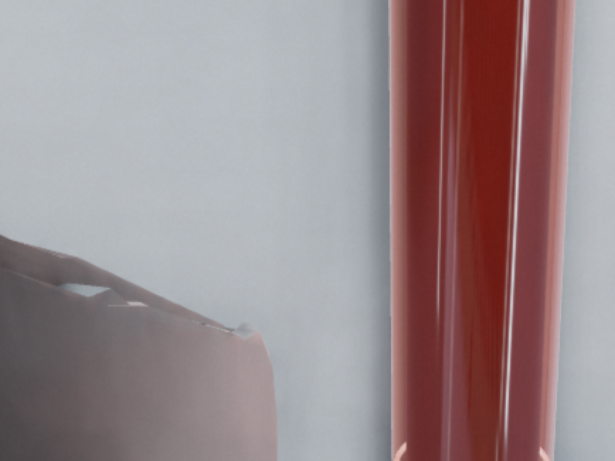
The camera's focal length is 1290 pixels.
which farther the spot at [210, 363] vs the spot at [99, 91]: the spot at [99, 91]
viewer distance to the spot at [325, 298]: 12.2 cm
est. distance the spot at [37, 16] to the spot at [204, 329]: 6.5 cm
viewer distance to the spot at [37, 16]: 11.3 cm
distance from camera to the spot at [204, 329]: 5.5 cm
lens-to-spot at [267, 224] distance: 12.0 cm
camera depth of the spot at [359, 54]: 11.4 cm
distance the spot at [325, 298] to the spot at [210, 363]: 6.7 cm
